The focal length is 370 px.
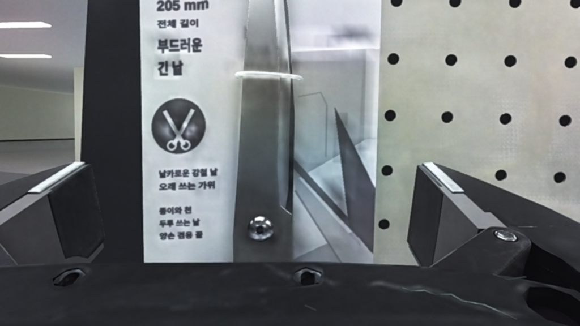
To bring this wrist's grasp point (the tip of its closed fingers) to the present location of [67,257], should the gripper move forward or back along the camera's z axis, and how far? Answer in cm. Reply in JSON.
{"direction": "back", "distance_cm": 3.3}

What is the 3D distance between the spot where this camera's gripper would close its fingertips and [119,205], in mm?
188

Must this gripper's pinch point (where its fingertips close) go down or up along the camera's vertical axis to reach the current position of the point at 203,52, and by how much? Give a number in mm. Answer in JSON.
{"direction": "up", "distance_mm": 41}

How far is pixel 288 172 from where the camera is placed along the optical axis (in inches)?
4.41

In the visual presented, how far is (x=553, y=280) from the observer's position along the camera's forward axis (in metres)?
0.070

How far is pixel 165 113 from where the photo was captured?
115mm

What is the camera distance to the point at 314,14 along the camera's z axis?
113mm

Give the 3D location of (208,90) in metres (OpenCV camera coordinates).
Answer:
(-0.025, -0.022, 0.114)

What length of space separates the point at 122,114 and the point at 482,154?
0.242 meters

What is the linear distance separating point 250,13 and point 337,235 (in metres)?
0.072

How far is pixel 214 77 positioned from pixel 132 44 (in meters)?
0.198

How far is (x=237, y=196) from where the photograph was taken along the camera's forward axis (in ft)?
0.364

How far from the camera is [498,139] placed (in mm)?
190

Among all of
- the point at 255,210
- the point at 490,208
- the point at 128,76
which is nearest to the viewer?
the point at 490,208

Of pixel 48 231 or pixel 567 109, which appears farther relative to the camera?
pixel 567 109

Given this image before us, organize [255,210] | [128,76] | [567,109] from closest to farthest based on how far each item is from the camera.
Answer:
[255,210]
[567,109]
[128,76]

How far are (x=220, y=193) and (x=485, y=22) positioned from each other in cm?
16.0

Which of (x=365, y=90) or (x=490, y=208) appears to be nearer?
(x=490, y=208)

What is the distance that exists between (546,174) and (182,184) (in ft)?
0.595

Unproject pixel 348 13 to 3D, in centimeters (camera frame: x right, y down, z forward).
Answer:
(1.8, -4.5, 11.3)

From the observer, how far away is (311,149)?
4.57 inches

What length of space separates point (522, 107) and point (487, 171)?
0.119 ft

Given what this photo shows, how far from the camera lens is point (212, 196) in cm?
11.7

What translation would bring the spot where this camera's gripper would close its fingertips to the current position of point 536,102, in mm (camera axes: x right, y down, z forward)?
(135, -38, 58)

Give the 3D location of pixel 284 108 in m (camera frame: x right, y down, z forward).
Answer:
(-0.002, -0.016, 0.110)

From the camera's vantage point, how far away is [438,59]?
0.189m
